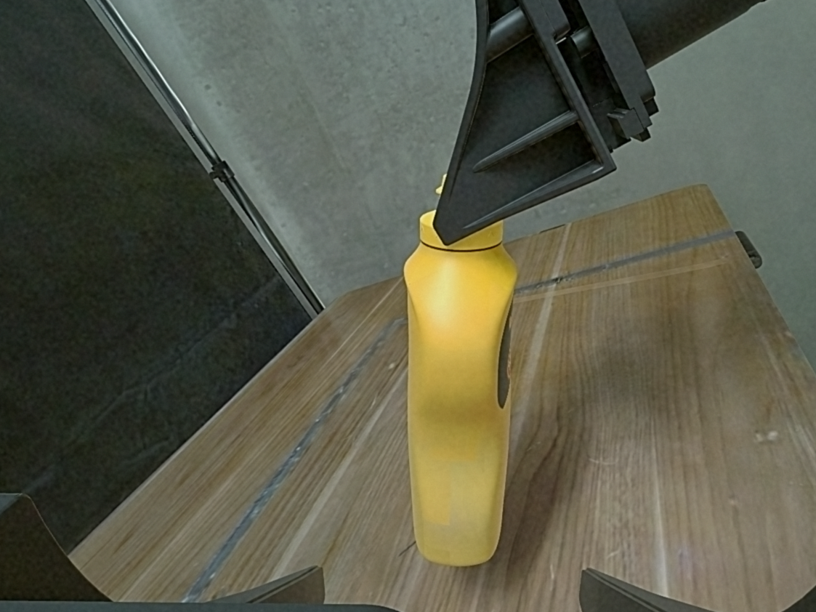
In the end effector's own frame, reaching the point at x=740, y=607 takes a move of 13.4 centimetres to the right, 9.4 centimetres down and 6.4 centimetres forward.
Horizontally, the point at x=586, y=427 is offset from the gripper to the right.
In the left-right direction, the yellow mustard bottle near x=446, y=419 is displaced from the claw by 0.3 centimetres to the left.
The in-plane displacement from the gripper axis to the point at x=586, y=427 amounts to 10.1 centimetres to the right and 10.7 centimetres down.
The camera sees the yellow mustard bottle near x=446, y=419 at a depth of 22.3 centimetres.
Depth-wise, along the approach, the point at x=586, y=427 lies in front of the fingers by 21.6 centimetres.
